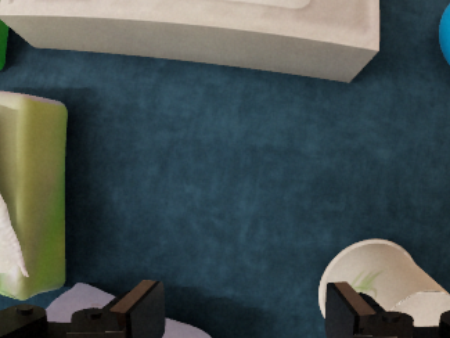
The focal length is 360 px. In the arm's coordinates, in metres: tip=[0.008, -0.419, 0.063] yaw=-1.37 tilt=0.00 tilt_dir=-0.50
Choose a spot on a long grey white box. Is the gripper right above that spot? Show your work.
Long grey white box: pixel (305, 18)
Going straight down, the gripper lands at: (248, 249)
Gap right in the picture: about 0.031 m
Gap up in the picture: about 0.134 m
Picture right, in the arm's axes = (cos(yaw), sin(yaw)) = (cos(-1.37), sin(-1.37)) = (0.199, -0.980)
Picture up, in the arm's axes = (-sin(yaw), cos(yaw)) = (0.980, 0.199)
Move = gap right * picture right + gap up * picture up = 0.031 * (0.199, -0.980) + 0.134 * (0.980, 0.199) = (0.137, -0.004) m
Goal = tip + move = (0.008, -0.419) + (0.137, -0.004) = (0.145, -0.423) m
Distance to move = sqrt(0.137^2 + (-0.004)^2) = 0.137 m
Lined up (within 0.02 m)? 0.137 >= 0.02, so no
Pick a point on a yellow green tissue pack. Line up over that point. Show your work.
Yellow green tissue pack: pixel (9, 133)
Going straight down, the gripper lands at: (248, 249)
Gap right in the picture: about -0.145 m
Gap up in the picture: about 0.070 m
Picture right, in the arm's axes = (cos(yaw), sin(yaw)) = (cos(-1.37), sin(-1.37)) = (0.199, -0.980)
Picture up, in the arm's axes = (-sin(yaw), cos(yaw)) = (0.980, 0.199)
Move = gap right * picture right + gap up * picture up = -0.145 * (0.199, -0.980) + 0.070 * (0.980, 0.199) = (0.040, 0.156) m
Goal = tip + move = (0.008, -0.419) + (0.040, 0.156) = (0.048, -0.263) m
Distance to move = sqrt(0.040^2 + 0.156^2) = 0.161 m
Lined up already (within 0.02 m)? 0.161 >= 0.02, so no
